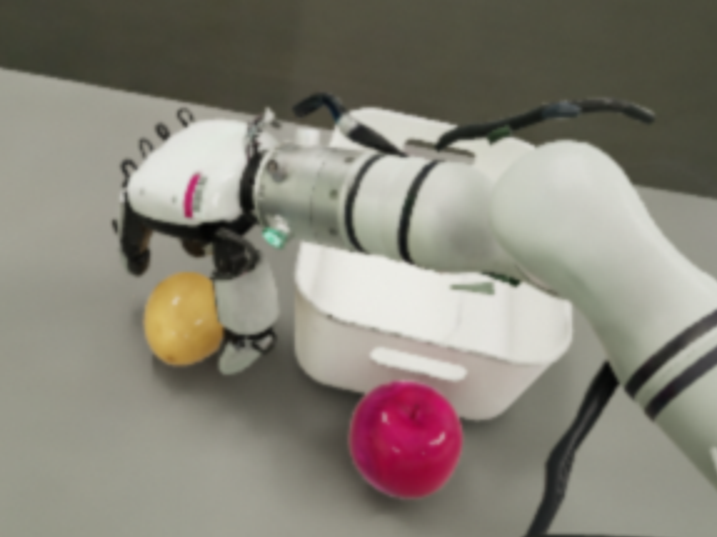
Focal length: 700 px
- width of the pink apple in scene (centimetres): 7
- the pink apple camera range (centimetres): 46
